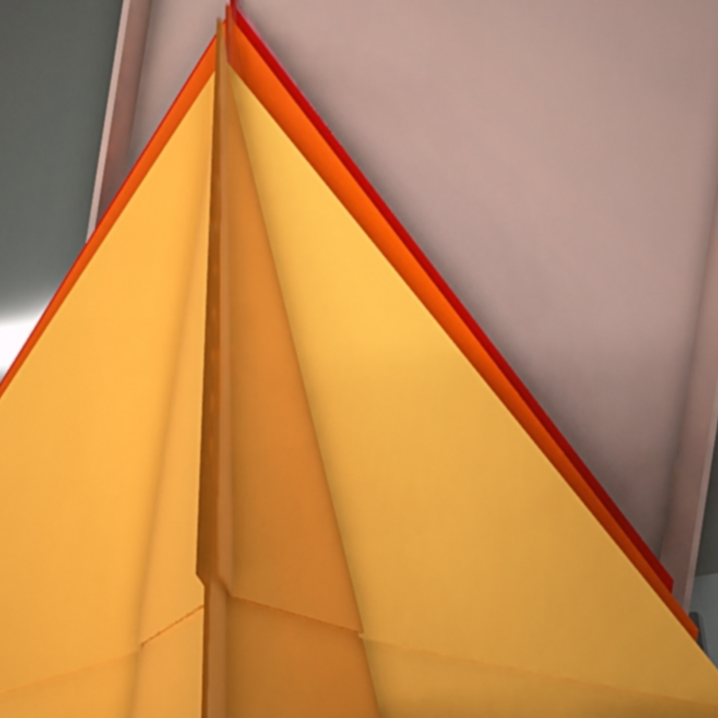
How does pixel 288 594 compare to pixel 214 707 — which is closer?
pixel 214 707

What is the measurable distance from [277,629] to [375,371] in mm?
43

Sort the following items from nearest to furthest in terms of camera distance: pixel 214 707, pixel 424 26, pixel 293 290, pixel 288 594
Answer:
1. pixel 214 707
2. pixel 288 594
3. pixel 293 290
4. pixel 424 26

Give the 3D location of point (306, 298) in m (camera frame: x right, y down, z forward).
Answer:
(-0.009, -0.010, 0.151)

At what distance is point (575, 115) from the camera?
194 millimetres

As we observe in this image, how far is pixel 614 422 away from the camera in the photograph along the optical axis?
19.3cm

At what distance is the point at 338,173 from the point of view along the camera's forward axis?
6.55 inches

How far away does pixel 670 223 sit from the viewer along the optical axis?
194 mm

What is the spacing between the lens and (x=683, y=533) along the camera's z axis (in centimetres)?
18.7

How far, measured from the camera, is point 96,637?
0.463 ft

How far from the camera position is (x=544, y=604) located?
13.7 cm

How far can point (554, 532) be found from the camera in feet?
0.454

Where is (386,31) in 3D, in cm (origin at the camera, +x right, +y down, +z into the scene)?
(0.6, -6.8, 19.3)

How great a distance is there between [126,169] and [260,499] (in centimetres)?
9.1

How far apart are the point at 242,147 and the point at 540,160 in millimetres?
69

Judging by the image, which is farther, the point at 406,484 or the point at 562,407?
the point at 562,407

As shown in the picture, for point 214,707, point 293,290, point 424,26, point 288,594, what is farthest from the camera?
point 424,26

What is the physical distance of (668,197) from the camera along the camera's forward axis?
19.4 centimetres

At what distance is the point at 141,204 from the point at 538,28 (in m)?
0.094

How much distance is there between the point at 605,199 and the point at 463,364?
0.069 m

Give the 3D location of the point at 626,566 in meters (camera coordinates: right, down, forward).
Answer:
(0.039, 0.030, 0.136)

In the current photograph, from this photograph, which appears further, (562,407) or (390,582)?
(562,407)
